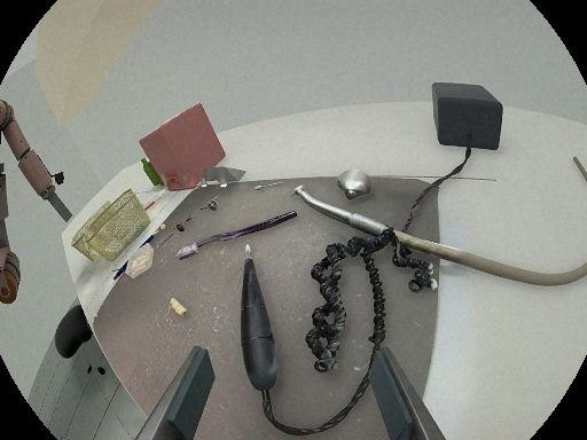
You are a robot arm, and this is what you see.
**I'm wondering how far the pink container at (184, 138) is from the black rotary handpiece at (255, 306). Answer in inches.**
Roughly 17.2 in.

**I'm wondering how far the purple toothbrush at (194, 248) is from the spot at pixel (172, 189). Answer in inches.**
Roughly 12.6 in.

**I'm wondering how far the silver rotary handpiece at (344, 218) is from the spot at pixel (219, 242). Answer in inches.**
Roughly 7.1 in.

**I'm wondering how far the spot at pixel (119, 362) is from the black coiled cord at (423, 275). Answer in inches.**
Roughly 15.0 in.

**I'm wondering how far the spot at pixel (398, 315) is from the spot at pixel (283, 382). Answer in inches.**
Roughly 4.4 in.

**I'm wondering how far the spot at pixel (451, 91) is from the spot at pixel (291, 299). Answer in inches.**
Roughly 16.2 in.

